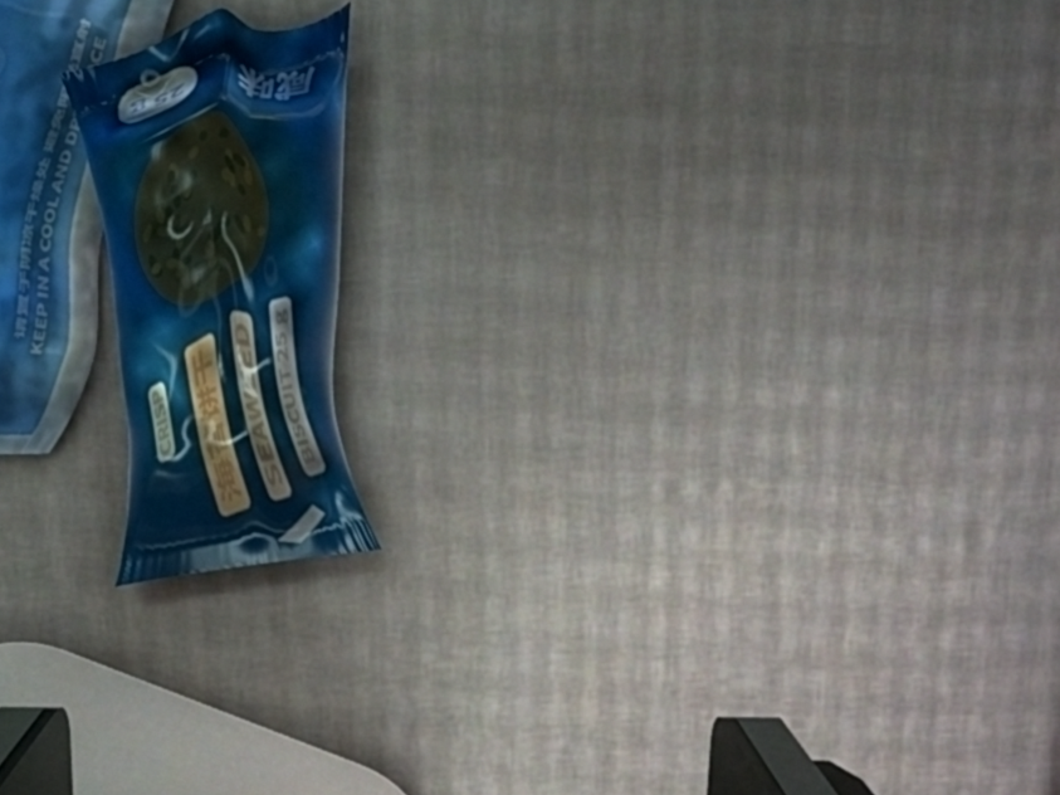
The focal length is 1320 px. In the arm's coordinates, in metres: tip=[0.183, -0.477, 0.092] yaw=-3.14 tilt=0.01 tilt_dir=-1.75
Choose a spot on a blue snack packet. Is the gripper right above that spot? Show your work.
Blue snack packet: pixel (242, 278)
Spot straight below the gripper: (401, 504)
Offset right in the picture: about -0.033 m
Offset up in the picture: about 0.054 m
Picture right, in the arm's axes = (cos(yaw), sin(yaw)) = (cos(-3.14), sin(-3.14)) = (-1.000, -0.002)
Picture up, in the arm's axes = (-sin(yaw), cos(yaw)) = (0.002, -1.000)
Move = offset right * picture right + offset up * picture up = -0.033 * (-1.000, -0.002) + 0.054 * (0.002, -1.000) = (0.033, -0.054) m
Goal = tip + move = (0.183, -0.477) + (0.033, -0.054) = (0.216, -0.531) m
Length of the move = sqrt(0.033^2 + (-0.054)^2) = 0.063 m
Lined up (within 0.02 m)? 0.063 >= 0.02, so no
